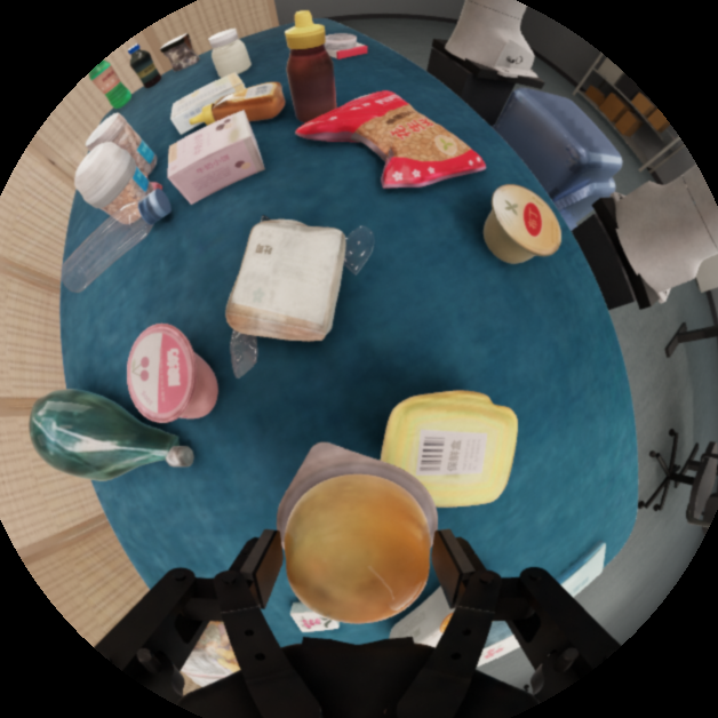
**Which is the far one, the beige round lidded cup at (x=509, y=233) or the spot at (x=629, y=449)? Answer in a sentence.**
That would be the spot at (x=629, y=449).

**Note to self: check how much farther the clear plastic bottle at (x=103, y=249) is from the camera than the orange jelly cup at (x=350, y=508). Tell me briefly.**
9.2 centimeters, approximately.

**Which lies at the greater depth: the red snack bag at (x=417, y=138) or the pink round lidded cup at (x=183, y=375)? Answer in a sentence.**
The red snack bag is farther.

**I'd like the distance from the camera to the bread at (x=277, y=265). Tell me briefly.**
18.5 centimeters or so.

**Please report the distance between the lens and the dark green glass bottle at (x=63, y=417). Answer in a sentence.**
That's 13.8 centimeters.

